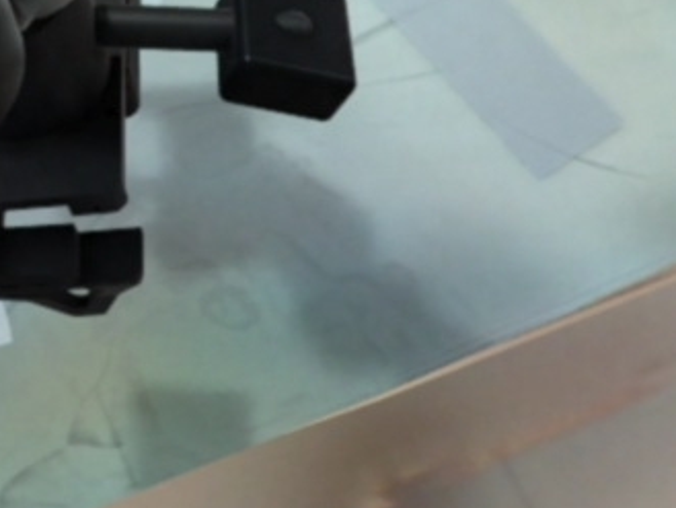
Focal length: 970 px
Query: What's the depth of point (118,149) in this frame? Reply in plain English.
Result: Estimated at 306 mm.
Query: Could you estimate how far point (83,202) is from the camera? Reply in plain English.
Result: Point (83,202) sits about 302 mm away.
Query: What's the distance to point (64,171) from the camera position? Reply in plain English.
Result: It's roughly 302 mm from the lens.
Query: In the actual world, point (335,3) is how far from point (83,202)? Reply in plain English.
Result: It comes to 108 mm.
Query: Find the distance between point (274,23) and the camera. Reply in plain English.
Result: Roughly 311 mm from the viewpoint.
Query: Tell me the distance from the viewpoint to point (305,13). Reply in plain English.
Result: Somewhere near 320 mm.
